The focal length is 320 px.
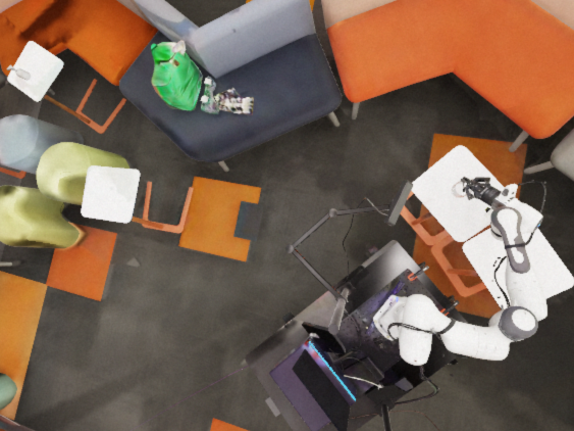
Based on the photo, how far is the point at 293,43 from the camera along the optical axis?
7.001 ft

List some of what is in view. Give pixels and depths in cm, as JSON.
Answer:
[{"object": "open laptop", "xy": [298, 371], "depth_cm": 128.8}, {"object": "green bag", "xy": [180, 94], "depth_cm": 207.5}]

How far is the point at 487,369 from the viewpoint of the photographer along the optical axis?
2085mm

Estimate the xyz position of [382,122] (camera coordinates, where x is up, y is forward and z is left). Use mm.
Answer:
(712, 2401, -731)

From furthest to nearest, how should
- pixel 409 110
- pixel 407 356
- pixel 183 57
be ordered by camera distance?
1. pixel 409 110
2. pixel 183 57
3. pixel 407 356

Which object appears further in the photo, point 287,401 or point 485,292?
point 485,292

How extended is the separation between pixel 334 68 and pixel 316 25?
0.425m

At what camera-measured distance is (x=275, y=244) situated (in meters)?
2.492

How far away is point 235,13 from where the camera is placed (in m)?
1.869

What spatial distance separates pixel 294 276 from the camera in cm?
243.5

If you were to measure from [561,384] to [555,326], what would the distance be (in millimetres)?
356

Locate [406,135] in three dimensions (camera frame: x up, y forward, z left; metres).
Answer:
(0.599, 2.352, -0.892)

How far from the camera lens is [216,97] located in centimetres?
222.2

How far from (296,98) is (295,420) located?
6.155 feet

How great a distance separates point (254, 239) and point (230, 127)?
0.881m

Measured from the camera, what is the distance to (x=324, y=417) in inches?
57.23

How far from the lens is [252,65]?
7.160 ft

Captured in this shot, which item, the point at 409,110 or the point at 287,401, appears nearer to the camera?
the point at 287,401
